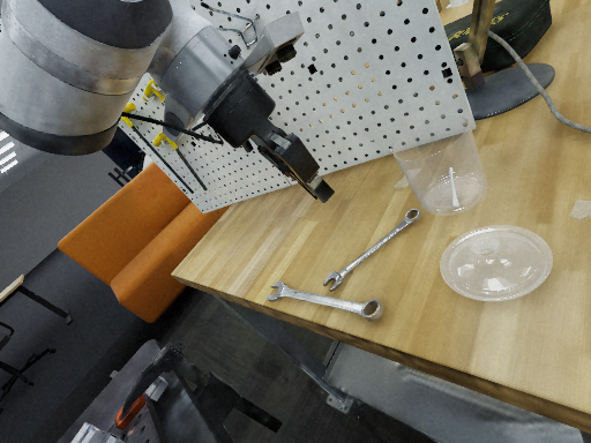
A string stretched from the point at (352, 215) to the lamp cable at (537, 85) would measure 31.0 centimetres.
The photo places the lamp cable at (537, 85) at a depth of 41.6 centimetres.
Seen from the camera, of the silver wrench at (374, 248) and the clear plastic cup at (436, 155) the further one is the silver wrench.
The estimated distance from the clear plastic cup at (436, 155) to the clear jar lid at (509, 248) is 11.6 centimetres.
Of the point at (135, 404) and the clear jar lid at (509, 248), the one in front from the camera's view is the clear jar lid at (509, 248).
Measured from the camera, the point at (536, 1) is 52.5 centimetres away.
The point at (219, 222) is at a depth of 87.0 centimetres.
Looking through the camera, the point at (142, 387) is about 38.6 centimetres away.
